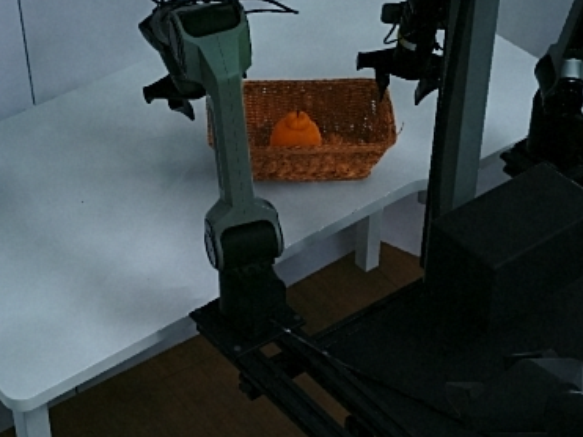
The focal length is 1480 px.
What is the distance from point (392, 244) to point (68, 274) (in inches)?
52.49

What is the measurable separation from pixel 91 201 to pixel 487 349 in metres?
0.692

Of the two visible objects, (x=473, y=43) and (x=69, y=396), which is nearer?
(x=473, y=43)

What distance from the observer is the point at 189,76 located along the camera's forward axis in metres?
1.912

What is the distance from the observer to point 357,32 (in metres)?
2.768

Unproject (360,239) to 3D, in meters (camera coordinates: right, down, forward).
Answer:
(0.155, 0.048, 3.327)

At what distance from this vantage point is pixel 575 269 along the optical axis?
2.078 metres

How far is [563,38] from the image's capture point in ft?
7.372

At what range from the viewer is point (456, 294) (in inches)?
79.67

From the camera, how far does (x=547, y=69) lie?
2292 mm

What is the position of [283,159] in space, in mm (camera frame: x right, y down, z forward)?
(-13, -93, 2359)

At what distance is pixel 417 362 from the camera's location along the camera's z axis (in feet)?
6.769

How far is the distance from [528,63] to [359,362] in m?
0.861

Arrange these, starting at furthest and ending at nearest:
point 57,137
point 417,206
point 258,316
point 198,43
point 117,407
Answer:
point 417,206 → point 117,407 → point 57,137 → point 258,316 → point 198,43

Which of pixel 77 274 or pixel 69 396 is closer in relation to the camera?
pixel 77 274

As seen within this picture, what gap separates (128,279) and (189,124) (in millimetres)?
403

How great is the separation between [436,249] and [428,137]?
0.530 metres

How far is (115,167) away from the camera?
2441 millimetres

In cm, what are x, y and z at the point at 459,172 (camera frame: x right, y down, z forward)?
(22.8, -6.3, 202.7)

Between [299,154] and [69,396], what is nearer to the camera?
[299,154]

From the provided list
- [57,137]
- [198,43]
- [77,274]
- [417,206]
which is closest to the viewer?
[198,43]

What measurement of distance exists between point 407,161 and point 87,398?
38.06 inches

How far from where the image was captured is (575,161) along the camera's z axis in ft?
7.667
